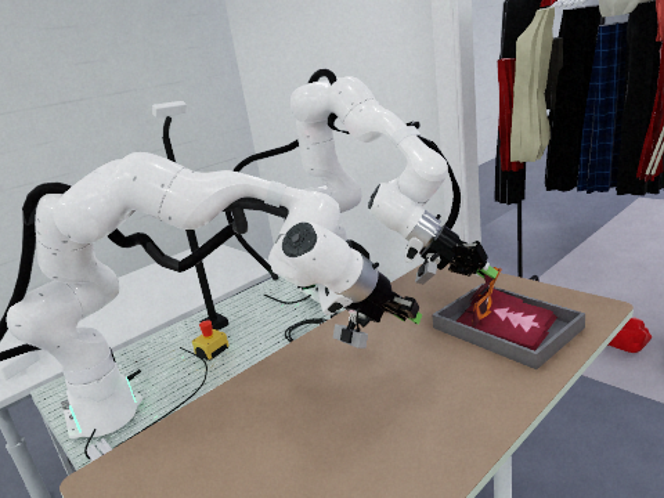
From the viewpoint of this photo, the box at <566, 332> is 1.13 m away.
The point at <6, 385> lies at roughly 1.55 m from the camera.
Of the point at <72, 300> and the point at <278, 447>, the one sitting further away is the point at <72, 300>.
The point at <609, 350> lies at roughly 2.54 m from the camera.
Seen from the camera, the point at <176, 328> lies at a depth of 1.72 m.
